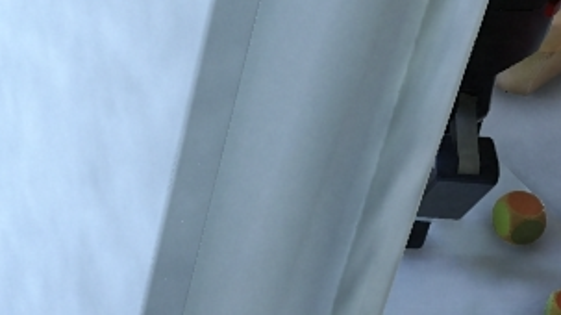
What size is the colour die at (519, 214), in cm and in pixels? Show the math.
True span ~ 2.5 cm
Endpoints: (519, 191), (519, 244)
Apparent span = 244 - 191 = 53 px
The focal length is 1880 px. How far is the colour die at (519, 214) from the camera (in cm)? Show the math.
Distance from the camera = focal length * true span / apparent span = 1880 * 2.5 / 53 = 88.7 cm
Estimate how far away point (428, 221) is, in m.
0.863
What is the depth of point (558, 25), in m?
1.020
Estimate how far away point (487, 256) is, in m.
0.899
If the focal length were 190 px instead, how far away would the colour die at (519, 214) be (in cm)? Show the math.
Distance from the camera = focal length * true span / apparent span = 190 * 2.5 / 53 = 9.0 cm
